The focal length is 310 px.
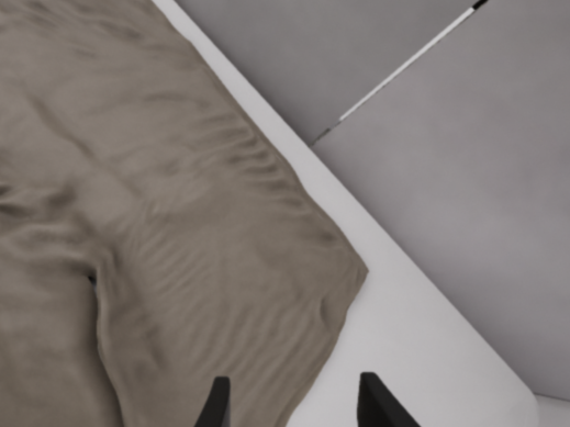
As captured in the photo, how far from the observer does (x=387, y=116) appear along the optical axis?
29.0 cm

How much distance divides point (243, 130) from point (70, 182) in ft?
0.524

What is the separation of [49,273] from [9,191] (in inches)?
2.64

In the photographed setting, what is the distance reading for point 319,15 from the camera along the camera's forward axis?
0.258 metres

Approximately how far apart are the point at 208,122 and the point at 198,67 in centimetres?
6.1

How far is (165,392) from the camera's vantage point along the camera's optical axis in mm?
228

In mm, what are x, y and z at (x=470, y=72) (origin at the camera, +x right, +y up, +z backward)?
(132, 103, -229)

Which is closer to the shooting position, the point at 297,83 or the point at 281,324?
the point at 281,324

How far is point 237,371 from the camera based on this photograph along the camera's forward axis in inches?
10.07

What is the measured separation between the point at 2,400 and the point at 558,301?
431 mm

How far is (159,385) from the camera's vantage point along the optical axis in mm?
226

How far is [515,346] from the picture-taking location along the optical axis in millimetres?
384

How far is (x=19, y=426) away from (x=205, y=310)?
5.01 inches

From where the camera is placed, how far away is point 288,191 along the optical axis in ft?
1.022

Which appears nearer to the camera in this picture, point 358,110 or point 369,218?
point 358,110

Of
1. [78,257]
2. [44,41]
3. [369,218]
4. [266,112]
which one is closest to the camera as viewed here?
[78,257]

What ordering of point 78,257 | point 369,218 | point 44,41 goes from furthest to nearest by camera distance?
1. point 369,218
2. point 44,41
3. point 78,257

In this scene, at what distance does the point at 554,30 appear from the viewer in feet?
0.626

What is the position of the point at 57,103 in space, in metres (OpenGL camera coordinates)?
(-0.192, 0.093, -0.236)

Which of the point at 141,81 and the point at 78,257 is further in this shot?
the point at 141,81

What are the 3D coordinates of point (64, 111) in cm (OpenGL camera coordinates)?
(-18.6, 8.6, -23.7)

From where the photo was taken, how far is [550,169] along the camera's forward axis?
0.799 feet

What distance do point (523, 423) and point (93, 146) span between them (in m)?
0.526
